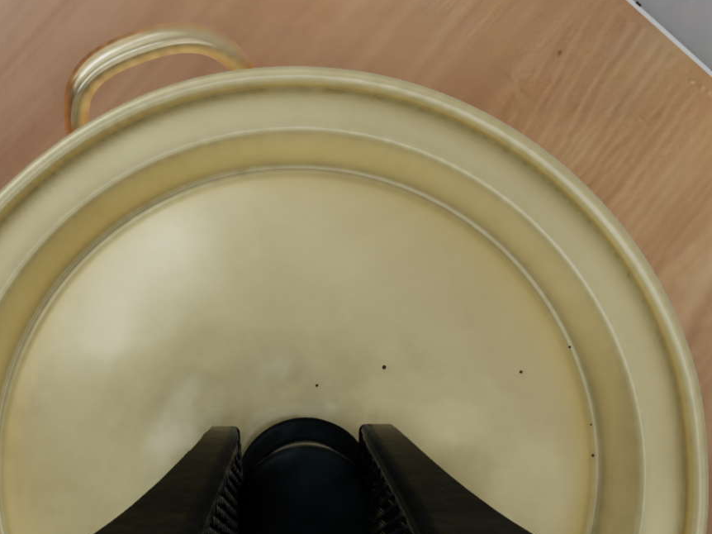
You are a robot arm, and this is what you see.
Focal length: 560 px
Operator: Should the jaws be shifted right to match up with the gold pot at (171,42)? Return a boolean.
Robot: false
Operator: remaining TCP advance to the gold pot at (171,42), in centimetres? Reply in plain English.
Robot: The along-axis distance from the fingertips to the gold pot at (171,42) works out to 5.7 cm.
